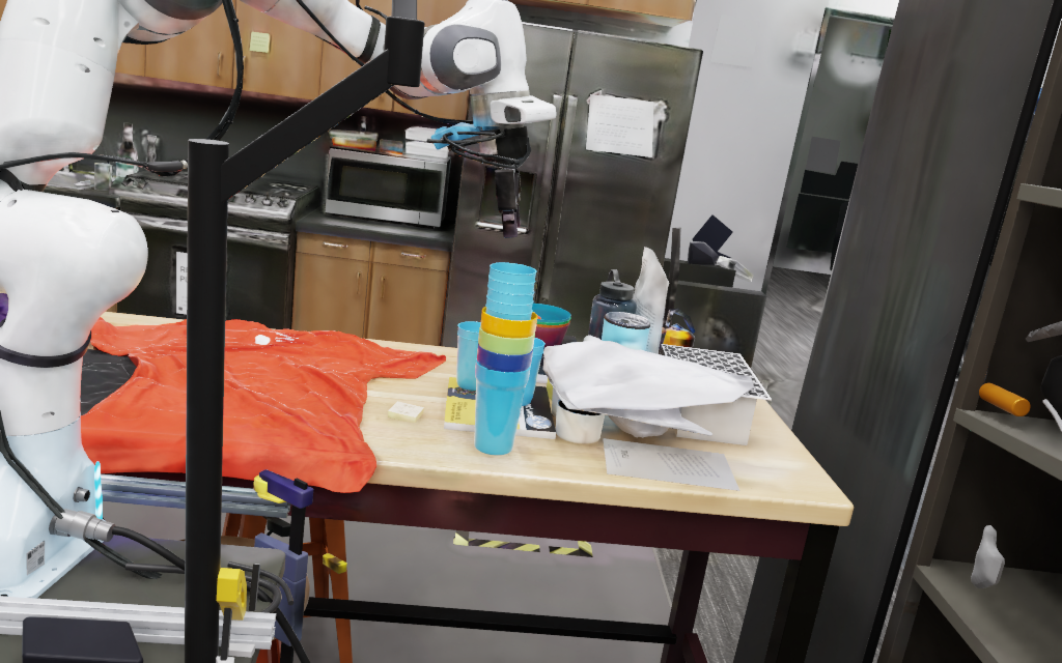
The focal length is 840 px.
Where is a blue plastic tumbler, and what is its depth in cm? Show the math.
Location: (508, 395)
Edge pixels: (476, 405), (520, 411)
Size in the image = sqrt((520 - 476)^2 + (411 - 405)^2) = 44 px
Real size ≈ 7.1 cm
Depth = focal length * real size / size in the image = 840 * 7.1 / 44 = 135.5 cm
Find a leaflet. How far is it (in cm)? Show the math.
Location: (645, 454)
Edge pixels: (604, 456), (732, 472)
Size in the image = sqrt((732 - 604)^2 + (472 - 456)^2) = 129 px
Real size ≈ 21.5 cm
Depth = focal length * real size / size in the image = 840 * 21.5 / 129 = 140.0 cm
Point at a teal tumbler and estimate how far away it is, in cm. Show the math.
Location: (630, 341)
Edge pixels: (602, 328), (648, 338)
Size in the image = sqrt((648 - 602)^2 + (338 - 328)^2) = 47 px
Real size ≈ 8.6 cm
Depth = focal length * real size / size in the image = 840 * 8.6 / 47 = 153.7 cm
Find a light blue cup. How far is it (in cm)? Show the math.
Location: (520, 270)
Edge pixels: (489, 271), (535, 275)
Size in the image = sqrt((535 - 489)^2 + (275 - 271)^2) = 46 px
Real size ≈ 7.0 cm
Depth = focal length * real size / size in the image = 840 * 7.0 / 46 = 127.8 cm
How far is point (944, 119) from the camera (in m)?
1.658
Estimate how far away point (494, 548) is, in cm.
300.8
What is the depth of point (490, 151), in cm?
126.0
